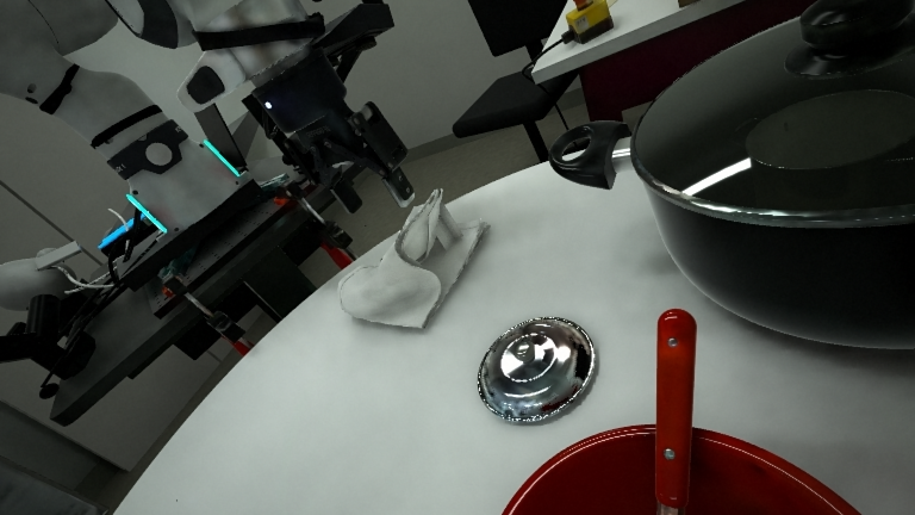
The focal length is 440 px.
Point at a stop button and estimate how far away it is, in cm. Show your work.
Pixel: (592, 22)
Edge pixels: (567, 22), (613, 22)
Apparent size = 613 - 567 = 46 px
Physical size ~ 9.5 cm
Distance from the camera = focal length * physical size / apparent size = 440 * 9.5 / 46 = 90.9 cm
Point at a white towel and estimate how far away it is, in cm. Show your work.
Pixel: (424, 275)
Edge pixels: (370, 320), (450, 215)
Apparent size = sqrt((450 - 370)**2 + (320 - 215)**2) = 132 px
Physical size ~ 15.5 cm
Distance from the camera = focal length * physical size / apparent size = 440 * 15.5 / 132 = 51.7 cm
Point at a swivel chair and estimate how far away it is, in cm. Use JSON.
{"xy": [492, 111], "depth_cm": 172.2}
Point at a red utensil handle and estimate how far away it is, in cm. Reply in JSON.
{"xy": [678, 458], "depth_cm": 19.6}
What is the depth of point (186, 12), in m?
0.360
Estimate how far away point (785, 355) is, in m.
0.267
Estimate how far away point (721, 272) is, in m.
0.259
